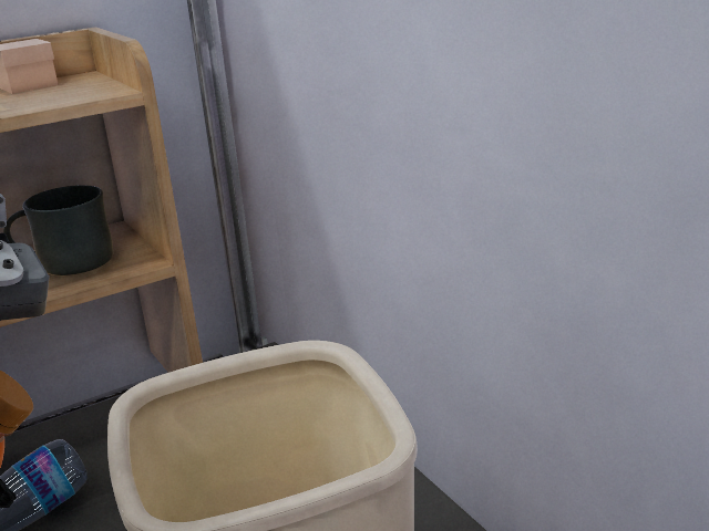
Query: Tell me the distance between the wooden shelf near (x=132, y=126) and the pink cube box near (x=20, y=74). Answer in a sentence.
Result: From the wooden shelf near (x=132, y=126) to the pink cube box near (x=20, y=74) it is 14.0 centimetres.
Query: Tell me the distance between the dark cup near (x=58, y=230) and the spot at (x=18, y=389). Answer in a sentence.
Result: From the dark cup near (x=58, y=230) to the spot at (x=18, y=389) it is 51.9 centimetres.
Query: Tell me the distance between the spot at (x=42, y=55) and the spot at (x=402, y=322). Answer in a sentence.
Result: From the spot at (x=42, y=55) to the spot at (x=402, y=322) it is 53.2 centimetres.
